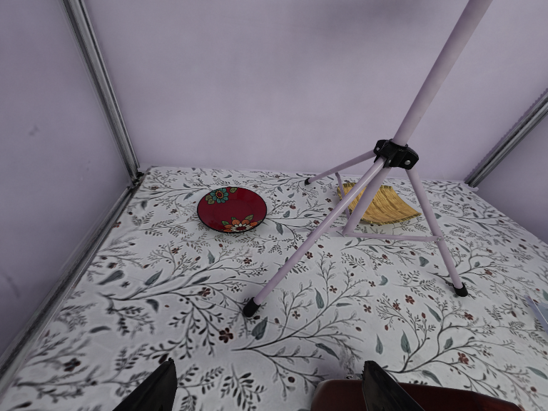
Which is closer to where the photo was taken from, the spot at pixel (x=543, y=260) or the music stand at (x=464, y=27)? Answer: The music stand at (x=464, y=27).
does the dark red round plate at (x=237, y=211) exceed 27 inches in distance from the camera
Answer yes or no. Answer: No.
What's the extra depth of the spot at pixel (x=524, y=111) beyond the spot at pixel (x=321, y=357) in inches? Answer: 14.0 inches.
